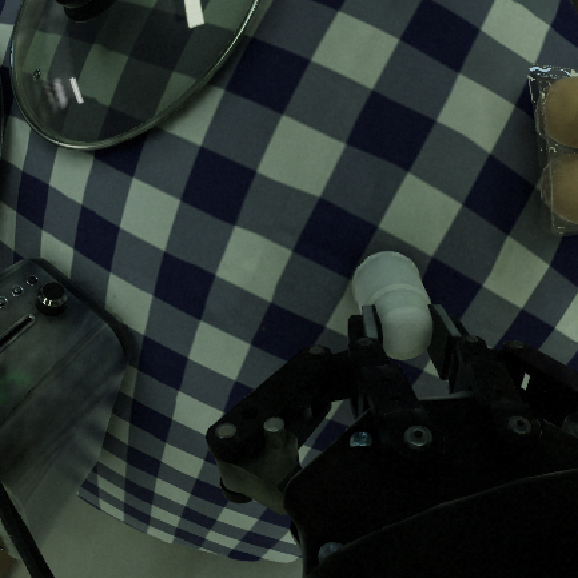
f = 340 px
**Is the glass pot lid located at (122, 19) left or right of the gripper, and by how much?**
left 17.0 centimeters

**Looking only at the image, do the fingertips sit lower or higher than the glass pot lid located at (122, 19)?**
lower

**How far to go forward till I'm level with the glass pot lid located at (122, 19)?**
approximately 3.2 centimeters

